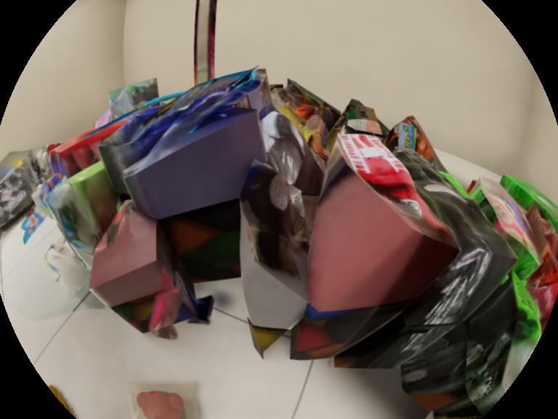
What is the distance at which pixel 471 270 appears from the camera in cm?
9.2

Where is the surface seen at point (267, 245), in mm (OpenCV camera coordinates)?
(-8, 26, 141)

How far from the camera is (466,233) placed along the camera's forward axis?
106 millimetres

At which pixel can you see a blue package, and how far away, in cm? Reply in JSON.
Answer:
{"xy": [227, 142], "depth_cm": 14.7}

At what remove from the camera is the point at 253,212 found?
5.64 inches

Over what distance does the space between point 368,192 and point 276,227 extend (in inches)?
2.86

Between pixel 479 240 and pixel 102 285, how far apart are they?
0.316 meters

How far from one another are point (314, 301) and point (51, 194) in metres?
0.335

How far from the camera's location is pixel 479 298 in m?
0.100

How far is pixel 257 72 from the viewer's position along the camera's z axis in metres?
0.235

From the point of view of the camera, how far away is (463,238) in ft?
0.345

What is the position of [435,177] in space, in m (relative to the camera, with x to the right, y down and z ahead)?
(0.208, -0.043, 0.208)

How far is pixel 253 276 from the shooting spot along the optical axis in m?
0.128

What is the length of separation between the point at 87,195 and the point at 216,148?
0.629 ft

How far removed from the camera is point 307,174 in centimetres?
29.8

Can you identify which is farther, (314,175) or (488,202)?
(314,175)

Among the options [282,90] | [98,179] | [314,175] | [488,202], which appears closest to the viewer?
[488,202]

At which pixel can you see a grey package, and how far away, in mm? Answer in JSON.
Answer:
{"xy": [267, 217], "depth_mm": 149}

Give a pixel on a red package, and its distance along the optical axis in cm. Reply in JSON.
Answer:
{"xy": [399, 253], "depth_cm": 9.9}
